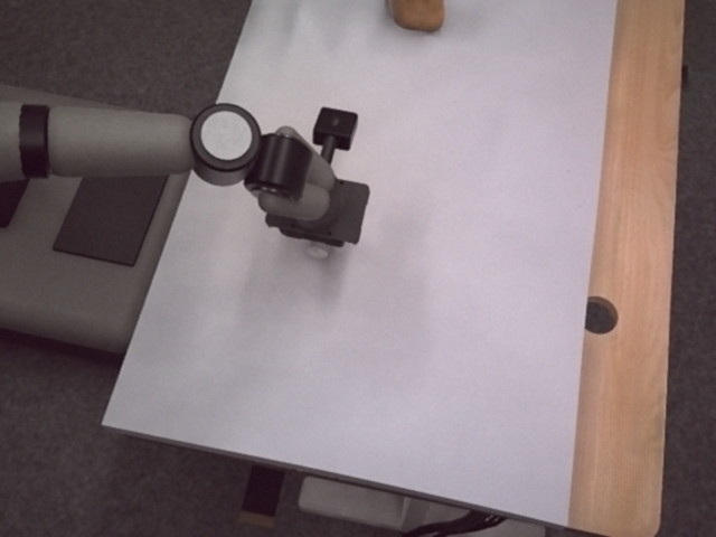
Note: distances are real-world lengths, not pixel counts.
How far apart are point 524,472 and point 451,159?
0.395 m

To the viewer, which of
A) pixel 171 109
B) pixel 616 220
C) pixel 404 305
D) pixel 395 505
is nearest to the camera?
pixel 404 305

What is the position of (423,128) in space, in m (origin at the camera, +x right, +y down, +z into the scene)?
(0.084, -0.179, 1.087)

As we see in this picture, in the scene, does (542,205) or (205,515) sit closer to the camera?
(542,205)

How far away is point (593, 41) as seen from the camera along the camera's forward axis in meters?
1.153

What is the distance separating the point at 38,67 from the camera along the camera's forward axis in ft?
6.254

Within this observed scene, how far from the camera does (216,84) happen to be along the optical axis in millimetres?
1888

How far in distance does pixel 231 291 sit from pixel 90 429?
70.1 cm

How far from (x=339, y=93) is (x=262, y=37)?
0.140 meters

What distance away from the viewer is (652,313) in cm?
99.8

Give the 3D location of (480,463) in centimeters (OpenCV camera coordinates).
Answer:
(12.9, 20.5, 89.5)

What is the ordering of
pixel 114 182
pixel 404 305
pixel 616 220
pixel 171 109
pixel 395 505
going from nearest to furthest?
1. pixel 404 305
2. pixel 616 220
3. pixel 395 505
4. pixel 114 182
5. pixel 171 109

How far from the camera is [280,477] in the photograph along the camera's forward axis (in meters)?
1.499

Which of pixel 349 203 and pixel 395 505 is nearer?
pixel 349 203

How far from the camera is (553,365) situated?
945mm

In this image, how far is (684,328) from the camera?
163.3 centimetres

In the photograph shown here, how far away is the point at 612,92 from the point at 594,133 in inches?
3.75

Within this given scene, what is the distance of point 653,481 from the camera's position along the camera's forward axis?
910 mm

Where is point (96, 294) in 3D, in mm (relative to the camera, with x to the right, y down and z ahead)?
(-443, 45, 1445)

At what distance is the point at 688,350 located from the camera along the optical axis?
1.612 metres

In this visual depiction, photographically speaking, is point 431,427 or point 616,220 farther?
point 616,220

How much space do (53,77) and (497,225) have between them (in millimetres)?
1269

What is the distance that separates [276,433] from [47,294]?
2.319ft
